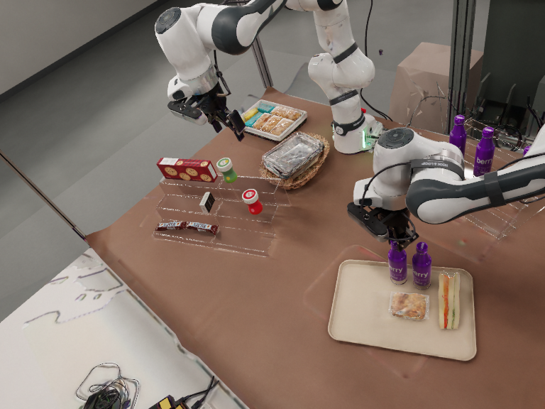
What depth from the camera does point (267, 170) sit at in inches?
63.66

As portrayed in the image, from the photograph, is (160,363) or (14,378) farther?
(14,378)

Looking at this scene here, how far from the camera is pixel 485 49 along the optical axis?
1690mm

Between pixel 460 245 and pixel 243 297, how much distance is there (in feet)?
2.29

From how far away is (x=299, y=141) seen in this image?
1642 millimetres

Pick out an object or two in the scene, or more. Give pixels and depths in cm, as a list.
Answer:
- red jar [252, 197]: 132.0 cm
- rectangular food container [307, 154]: 157.7 cm
- sandwich [447, 284]: 101.5 cm
- clear step rack [237, 236]: 141.7 cm
- dark red cookie box [168, 165]: 148.5 cm

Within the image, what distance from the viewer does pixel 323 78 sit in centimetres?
138.7

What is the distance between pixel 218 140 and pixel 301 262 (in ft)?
2.89

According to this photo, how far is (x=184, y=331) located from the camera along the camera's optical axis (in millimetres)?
1245

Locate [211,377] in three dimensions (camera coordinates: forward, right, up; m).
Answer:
(1.130, -0.177, -0.505)

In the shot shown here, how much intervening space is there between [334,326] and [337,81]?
821 mm

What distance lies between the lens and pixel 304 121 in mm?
1807

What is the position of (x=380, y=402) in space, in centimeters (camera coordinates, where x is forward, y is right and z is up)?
(95.7, 26.8, -49.1)

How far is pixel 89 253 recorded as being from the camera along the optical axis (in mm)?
1639

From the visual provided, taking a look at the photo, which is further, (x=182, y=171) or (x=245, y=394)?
(x=182, y=171)

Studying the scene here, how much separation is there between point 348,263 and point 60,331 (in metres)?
1.05

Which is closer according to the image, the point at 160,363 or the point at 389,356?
the point at 389,356

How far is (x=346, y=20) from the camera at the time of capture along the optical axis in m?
1.22
